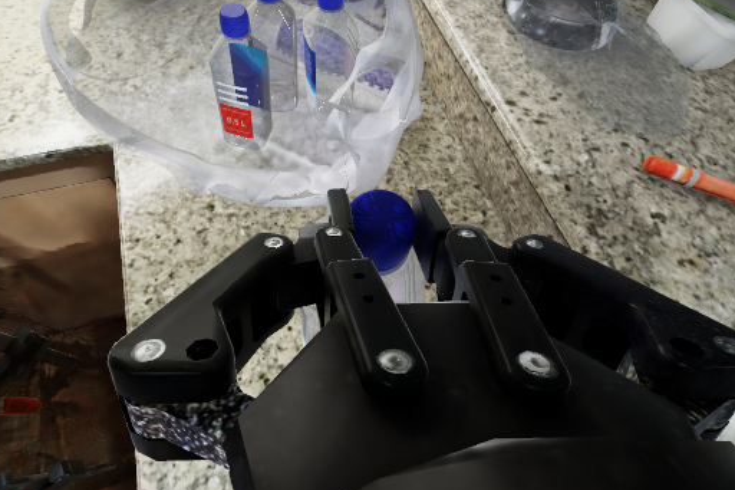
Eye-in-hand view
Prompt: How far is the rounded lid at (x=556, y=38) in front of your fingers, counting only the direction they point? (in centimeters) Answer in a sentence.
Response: Moving straight along its axis, the tool tip reaches the level of the rounded lid at (x=556, y=38) after 36.1 cm.

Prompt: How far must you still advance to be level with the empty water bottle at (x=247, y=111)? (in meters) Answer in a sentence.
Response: The fingertips would draw level with the empty water bottle at (x=247, y=111) after a forward move of 0.349 m.

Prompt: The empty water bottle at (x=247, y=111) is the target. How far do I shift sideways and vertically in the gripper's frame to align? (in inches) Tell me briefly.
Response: Move 4.1 in left and 1.1 in down.

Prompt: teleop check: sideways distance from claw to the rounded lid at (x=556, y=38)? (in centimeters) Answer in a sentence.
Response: The lateral shift required before the jaws line up with the rounded lid at (x=556, y=38) is 26.3 cm right.

